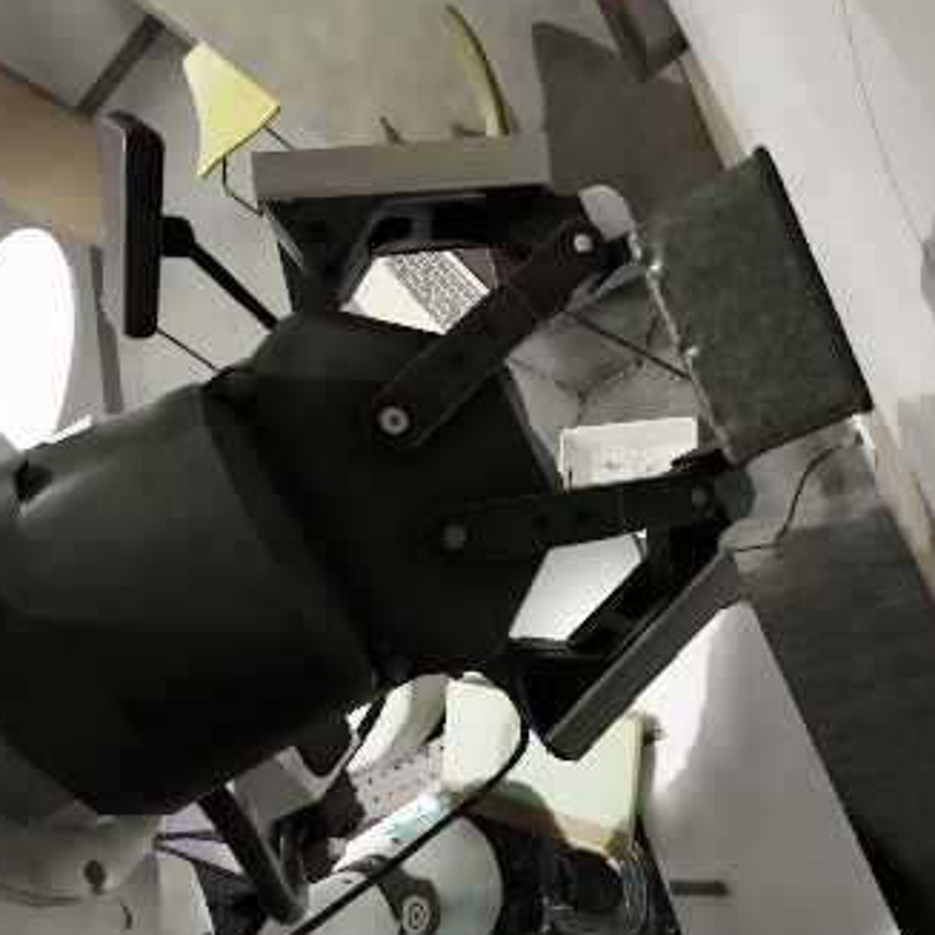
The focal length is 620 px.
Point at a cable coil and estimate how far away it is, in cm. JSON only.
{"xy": [601, 930], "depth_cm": 63.7}
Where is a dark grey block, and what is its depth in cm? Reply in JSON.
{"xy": [753, 364], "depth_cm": 11.4}
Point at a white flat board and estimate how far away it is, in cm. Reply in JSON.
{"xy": [770, 807], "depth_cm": 55.1}
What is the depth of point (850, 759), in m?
1.438
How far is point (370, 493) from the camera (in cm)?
12.7
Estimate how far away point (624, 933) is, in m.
0.635
